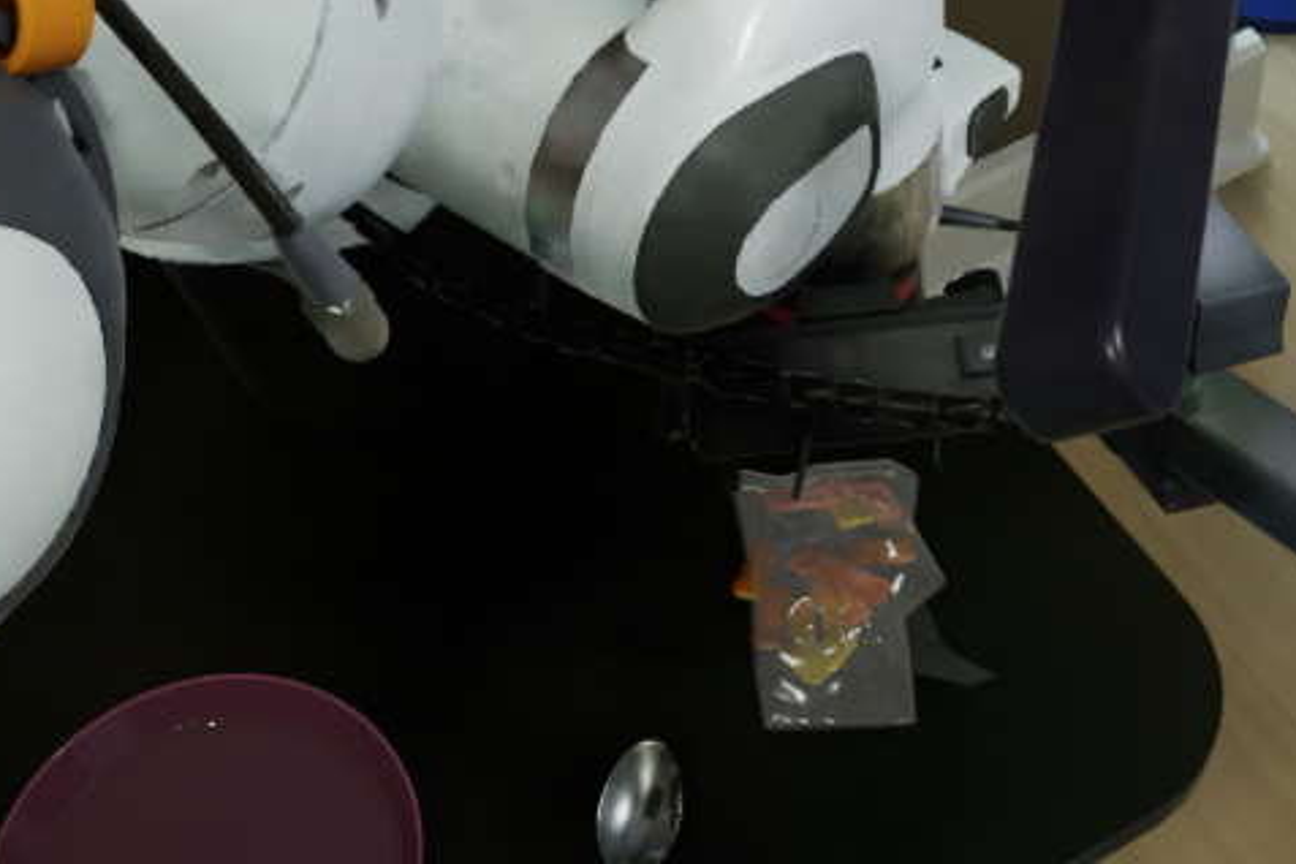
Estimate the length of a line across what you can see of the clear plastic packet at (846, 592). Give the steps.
True size ≈ 8.8 cm
Endpoints: (750, 614), (939, 571)
Size in pixels = √((939 - 750)² + (614 - 571)²) = 194 px
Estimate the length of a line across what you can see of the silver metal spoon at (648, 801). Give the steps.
True size ≈ 3.5 cm
Endpoints: (600, 801), (681, 801)
Size in pixels = 681 - 600 = 81 px
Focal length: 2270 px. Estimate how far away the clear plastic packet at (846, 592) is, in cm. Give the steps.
Distance = focal length · true size / size in pixels = 2270 · 8.8 / 194 = 103.0 cm
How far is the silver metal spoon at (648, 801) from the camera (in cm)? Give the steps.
Distance = focal length · true size / size in pixels = 2270 · 3.5 / 81 = 98.1 cm
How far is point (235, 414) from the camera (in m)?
1.145
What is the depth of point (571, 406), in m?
1.130
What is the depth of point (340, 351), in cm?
52.2
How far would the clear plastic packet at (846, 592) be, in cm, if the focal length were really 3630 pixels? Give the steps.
Distance = focal length · true size / size in pixels = 3630 · 8.8 / 194 = 164.7 cm
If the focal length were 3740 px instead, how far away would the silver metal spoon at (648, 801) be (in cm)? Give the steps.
Distance = focal length · true size / size in pixels = 3740 · 3.5 / 81 = 161.6 cm
